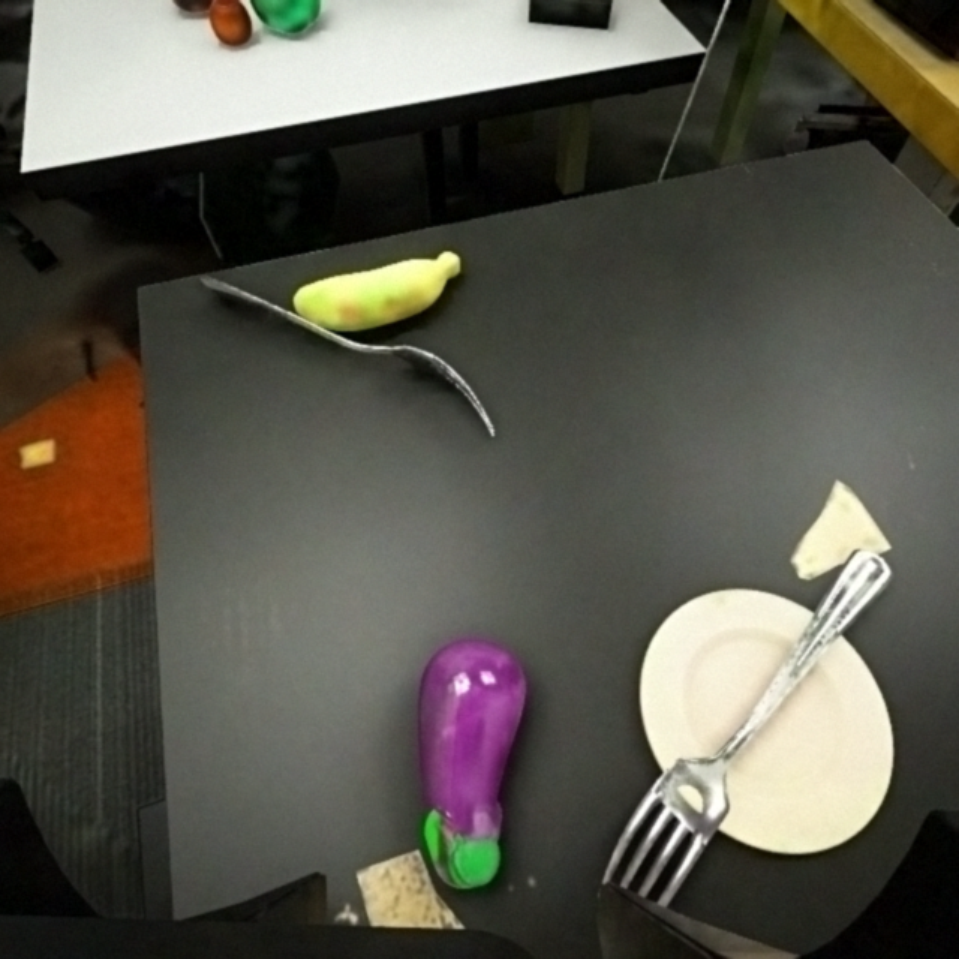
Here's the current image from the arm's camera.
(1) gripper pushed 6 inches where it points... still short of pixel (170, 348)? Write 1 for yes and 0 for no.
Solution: 1
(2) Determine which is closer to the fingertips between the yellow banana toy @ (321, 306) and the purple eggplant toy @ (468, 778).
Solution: The purple eggplant toy
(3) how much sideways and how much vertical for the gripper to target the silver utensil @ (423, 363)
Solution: Left 1.0 inches, up 4.0 inches
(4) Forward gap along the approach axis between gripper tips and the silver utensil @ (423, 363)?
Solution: 8.4 inches
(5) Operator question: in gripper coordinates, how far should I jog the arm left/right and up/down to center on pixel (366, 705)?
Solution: Left 1.6 inches, down 0.9 inches
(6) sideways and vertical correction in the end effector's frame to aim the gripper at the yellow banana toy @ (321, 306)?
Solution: Left 3.1 inches, up 5.1 inches
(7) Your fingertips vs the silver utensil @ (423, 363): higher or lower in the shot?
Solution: Lower
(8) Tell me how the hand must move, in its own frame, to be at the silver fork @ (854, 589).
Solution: Right 6.5 inches, up 0.5 inches, forward 5.0 inches
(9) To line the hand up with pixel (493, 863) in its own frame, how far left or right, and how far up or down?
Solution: Right 0.3 inches, down 1.9 inches
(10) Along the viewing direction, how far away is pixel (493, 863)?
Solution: 7.8 inches
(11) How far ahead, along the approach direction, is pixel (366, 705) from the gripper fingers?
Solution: 3.9 inches
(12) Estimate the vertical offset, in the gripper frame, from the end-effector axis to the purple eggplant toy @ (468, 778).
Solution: Down 0.9 inches
